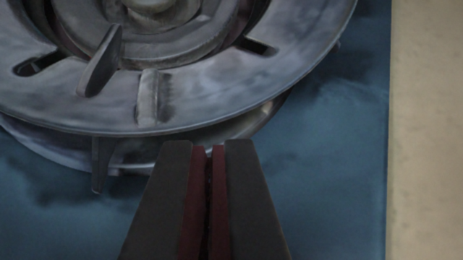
Operator: Okay so which is closer to the fingers, the grey burner ring at pixel x=296, y=27 or pixel x=46, y=162?
Robot: grey burner ring at pixel x=296, y=27
Operator: Relative to where the hand is now, is pixel x=148, y=80 left or right?
Robot: left
Operator: Please find the distance between pixel x=361, y=136 and the gripper's fingertips. In cm, please. Just the number.
Robot: 20.0
Operator: how far ahead of the gripper tips is pixel x=148, y=80 along its axis
In cm, please. Just the number.
Robot: 11.4
